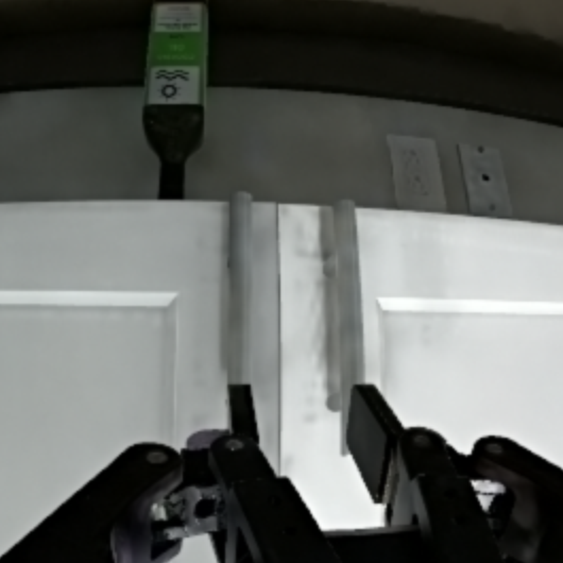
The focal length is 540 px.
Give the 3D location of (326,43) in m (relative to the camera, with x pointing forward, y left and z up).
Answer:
(0.750, -0.075, 0.355)

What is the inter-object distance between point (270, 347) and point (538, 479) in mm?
185

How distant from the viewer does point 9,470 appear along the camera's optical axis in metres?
0.247

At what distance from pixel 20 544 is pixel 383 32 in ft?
2.709

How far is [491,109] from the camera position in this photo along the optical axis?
77.5cm

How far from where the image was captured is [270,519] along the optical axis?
8.8 cm

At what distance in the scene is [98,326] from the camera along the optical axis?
27.8 cm

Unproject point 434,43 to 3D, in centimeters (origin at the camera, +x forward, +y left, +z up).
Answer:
(77.3, -25.1, 37.4)

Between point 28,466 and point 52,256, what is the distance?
0.386 ft

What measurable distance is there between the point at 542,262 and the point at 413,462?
25.9 cm

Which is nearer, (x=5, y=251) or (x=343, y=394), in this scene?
(x=343, y=394)

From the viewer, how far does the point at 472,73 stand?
2.559ft

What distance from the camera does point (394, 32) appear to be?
2.470ft

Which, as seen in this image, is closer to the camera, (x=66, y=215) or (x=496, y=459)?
(x=496, y=459)

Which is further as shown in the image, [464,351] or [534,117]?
[534,117]

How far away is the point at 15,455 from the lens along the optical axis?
0.250m

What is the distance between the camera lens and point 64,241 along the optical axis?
0.925 feet
